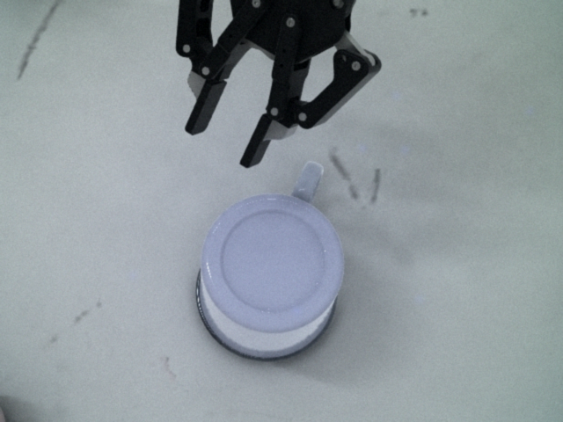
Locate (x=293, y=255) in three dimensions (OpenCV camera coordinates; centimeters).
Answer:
(0.8, 3.0, 79.3)

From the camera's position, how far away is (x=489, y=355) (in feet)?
2.898

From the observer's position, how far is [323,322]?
84.9cm

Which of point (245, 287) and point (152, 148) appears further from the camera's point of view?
point (152, 148)

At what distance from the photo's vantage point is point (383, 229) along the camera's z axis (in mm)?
907

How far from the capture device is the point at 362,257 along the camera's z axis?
2.952ft

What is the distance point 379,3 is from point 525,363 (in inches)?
12.45

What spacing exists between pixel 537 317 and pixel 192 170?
291 mm

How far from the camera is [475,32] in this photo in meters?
0.959

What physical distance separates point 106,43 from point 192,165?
125mm

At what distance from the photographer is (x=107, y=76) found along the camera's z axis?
93.0 cm

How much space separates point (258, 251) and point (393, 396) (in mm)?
169

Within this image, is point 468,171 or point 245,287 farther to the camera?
point 468,171

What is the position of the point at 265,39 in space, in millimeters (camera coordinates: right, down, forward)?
(-10, -106, 719)

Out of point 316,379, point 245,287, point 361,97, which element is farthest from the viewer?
point 361,97

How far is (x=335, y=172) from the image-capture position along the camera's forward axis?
918mm

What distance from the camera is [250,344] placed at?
2.728 feet
